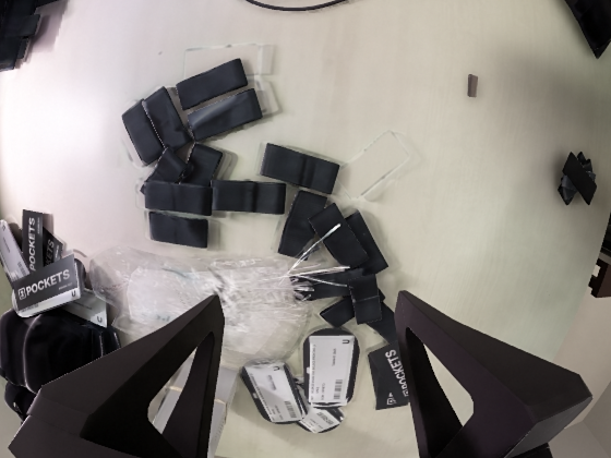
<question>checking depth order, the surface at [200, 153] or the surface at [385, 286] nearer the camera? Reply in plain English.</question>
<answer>Comparing the surface at [200, 153] with the surface at [385, 286], the nearer to the camera is the surface at [200, 153].</answer>
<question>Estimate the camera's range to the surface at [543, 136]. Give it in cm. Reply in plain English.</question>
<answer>The surface at [543, 136] has a depth from the camera of 21 cm.</answer>
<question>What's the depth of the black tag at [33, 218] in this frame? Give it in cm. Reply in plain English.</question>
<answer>By my estimate, the black tag at [33, 218] is 23 cm from the camera.</answer>
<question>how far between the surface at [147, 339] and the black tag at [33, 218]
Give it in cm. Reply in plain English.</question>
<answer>A string stretched from the surface at [147, 339] to the black tag at [33, 218] would measure 31 cm.</answer>
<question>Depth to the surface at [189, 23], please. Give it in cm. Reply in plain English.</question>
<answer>The surface at [189, 23] lies at roughly 19 cm from the camera.</answer>
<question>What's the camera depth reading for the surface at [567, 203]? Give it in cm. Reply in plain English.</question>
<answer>The range from the camera to the surface at [567, 203] is 23 cm.</answer>
